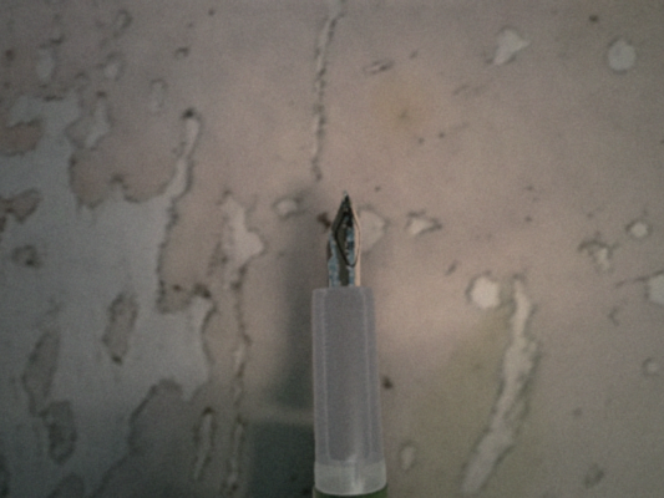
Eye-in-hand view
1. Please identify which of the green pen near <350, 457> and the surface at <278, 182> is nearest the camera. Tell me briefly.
The green pen near <350, 457> is closest.
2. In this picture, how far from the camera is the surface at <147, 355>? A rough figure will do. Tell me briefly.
Somewhere near 10 centimetres.
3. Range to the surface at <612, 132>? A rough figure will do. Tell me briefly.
The camera is 11 centimetres from the surface at <612, 132>.
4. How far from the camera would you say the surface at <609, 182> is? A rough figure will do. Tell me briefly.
Close to 10 centimetres.
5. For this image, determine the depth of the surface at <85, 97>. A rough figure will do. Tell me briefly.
That's 11 centimetres.
